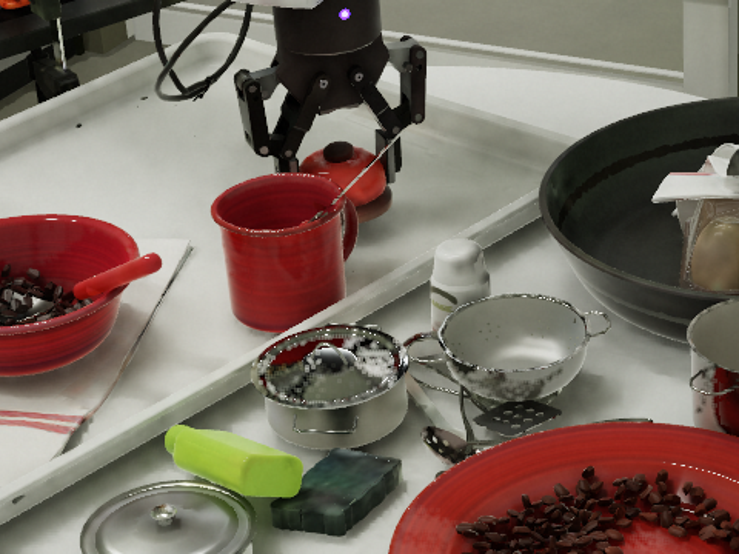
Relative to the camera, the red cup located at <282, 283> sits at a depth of 1.43 m.
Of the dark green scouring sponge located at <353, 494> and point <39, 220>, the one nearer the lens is the dark green scouring sponge located at <353, 494>.
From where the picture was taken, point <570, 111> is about 1.74 m away.
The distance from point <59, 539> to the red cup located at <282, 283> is 0.25 m.
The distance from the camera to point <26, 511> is 1.29 m.
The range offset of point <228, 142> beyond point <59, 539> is 0.46 m.
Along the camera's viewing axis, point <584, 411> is 1.35 m out.
